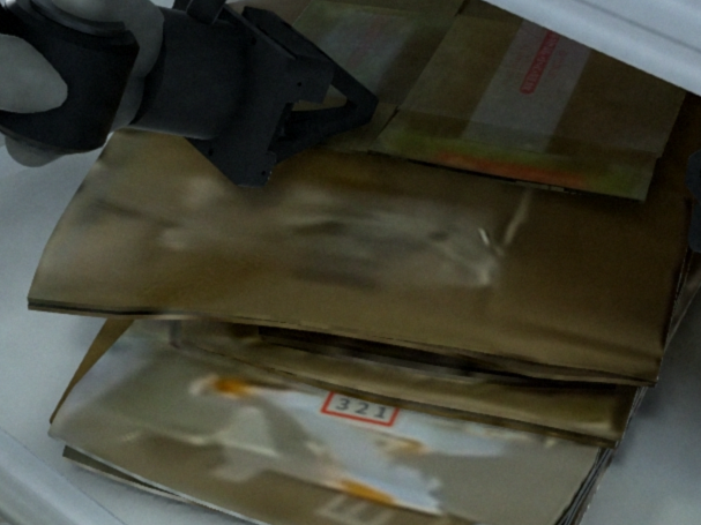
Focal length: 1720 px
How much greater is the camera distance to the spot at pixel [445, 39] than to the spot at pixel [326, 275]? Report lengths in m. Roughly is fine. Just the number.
0.15
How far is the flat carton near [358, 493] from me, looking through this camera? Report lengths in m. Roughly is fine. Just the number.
0.77
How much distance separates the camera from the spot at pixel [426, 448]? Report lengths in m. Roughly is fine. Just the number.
0.79
